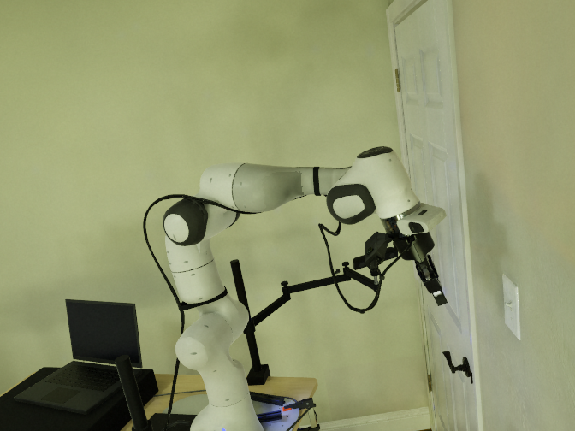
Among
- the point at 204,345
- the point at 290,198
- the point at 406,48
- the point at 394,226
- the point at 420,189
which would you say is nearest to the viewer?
the point at 394,226

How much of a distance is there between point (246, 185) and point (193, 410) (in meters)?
0.888

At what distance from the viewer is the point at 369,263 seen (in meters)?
0.933

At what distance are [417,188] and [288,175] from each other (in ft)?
3.377

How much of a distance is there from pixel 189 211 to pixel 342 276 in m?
0.892

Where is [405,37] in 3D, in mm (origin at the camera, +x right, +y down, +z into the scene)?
(438, -661, 1787)

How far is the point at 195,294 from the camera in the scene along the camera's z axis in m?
1.235

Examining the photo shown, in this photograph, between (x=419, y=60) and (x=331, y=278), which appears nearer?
(x=419, y=60)

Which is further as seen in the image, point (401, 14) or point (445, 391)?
point (445, 391)

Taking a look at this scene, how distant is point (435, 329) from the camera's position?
2.032 metres

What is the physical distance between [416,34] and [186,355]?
1216 millimetres

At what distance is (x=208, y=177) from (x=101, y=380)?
37.91 inches

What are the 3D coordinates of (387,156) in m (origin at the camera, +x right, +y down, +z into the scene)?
(0.191, -0.113, 0.915)

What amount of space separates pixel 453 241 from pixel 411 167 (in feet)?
2.011

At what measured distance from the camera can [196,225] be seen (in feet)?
3.650

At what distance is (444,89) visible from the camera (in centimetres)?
132.9

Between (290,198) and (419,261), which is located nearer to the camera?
(419,261)

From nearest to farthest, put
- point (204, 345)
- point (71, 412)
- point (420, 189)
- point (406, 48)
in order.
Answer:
point (204, 345)
point (71, 412)
point (406, 48)
point (420, 189)

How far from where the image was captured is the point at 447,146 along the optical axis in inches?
54.74

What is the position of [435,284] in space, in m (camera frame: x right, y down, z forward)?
(0.296, 0.138, 0.943)

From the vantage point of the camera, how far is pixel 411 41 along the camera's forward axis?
1.675 meters

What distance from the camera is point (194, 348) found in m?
1.193

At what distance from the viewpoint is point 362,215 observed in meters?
0.958
